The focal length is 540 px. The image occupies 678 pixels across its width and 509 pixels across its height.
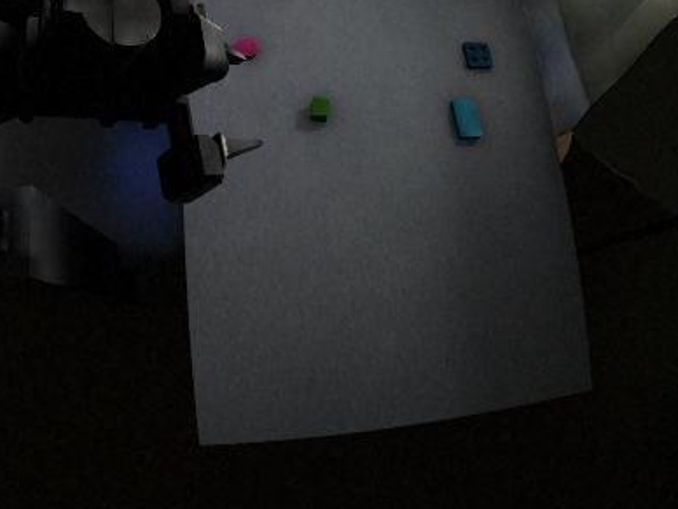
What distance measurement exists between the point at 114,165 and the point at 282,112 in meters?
0.673

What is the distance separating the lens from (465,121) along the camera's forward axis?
823 millimetres

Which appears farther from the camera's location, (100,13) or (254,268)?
(254,268)

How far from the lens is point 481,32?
87.1 centimetres

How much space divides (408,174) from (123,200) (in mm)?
780

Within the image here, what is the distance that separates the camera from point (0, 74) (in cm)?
29.4

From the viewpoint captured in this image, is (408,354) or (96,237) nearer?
(408,354)

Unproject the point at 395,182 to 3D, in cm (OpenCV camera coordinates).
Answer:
(8.6, -10.7, 80.5)

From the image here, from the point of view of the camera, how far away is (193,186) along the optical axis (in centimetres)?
40.3

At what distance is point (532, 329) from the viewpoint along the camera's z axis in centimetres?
80.4

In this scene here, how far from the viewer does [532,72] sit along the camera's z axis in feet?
2.867

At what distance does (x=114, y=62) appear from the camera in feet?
0.996

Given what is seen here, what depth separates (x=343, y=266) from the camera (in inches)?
30.51

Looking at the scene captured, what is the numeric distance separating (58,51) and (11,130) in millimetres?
1182

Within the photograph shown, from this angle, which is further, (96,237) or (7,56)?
(96,237)

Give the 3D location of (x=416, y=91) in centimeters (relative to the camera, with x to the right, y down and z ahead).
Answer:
(12.6, -26.0, 83.3)

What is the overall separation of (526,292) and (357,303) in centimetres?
27.1
